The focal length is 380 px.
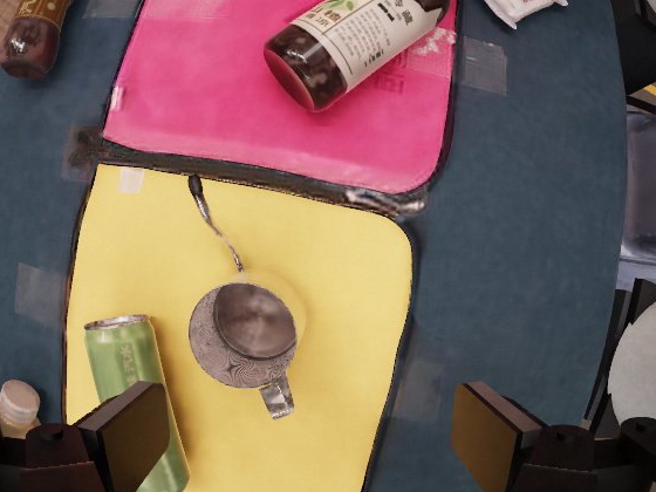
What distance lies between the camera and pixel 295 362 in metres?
0.29

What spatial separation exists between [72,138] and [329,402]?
32.5cm

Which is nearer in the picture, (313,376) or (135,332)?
(135,332)

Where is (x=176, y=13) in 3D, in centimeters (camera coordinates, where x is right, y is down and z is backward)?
(-13.9, -21.4, -28.7)

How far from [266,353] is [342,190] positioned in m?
0.14

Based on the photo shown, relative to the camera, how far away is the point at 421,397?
0.975ft

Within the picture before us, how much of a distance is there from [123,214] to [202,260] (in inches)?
3.15

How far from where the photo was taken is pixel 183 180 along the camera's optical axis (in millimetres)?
287

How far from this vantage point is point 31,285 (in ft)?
0.93

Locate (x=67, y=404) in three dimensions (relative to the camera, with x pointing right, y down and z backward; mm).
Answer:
(-244, 153, -281)

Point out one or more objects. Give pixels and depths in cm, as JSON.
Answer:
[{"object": "steel pitcher", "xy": [223, 339], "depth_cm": 28.5}, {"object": "dark juice bottle", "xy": [316, 80], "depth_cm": 23.2}, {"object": "soda bottle", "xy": [40, 29], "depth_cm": 23.7}]

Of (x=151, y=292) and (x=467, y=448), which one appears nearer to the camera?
(x=467, y=448)

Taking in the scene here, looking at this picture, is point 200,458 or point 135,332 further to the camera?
point 200,458

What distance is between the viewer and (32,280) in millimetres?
283

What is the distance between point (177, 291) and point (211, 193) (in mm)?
82

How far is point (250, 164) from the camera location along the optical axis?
289 millimetres

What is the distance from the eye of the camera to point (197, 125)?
28.8 centimetres

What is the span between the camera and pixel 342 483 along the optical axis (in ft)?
0.95
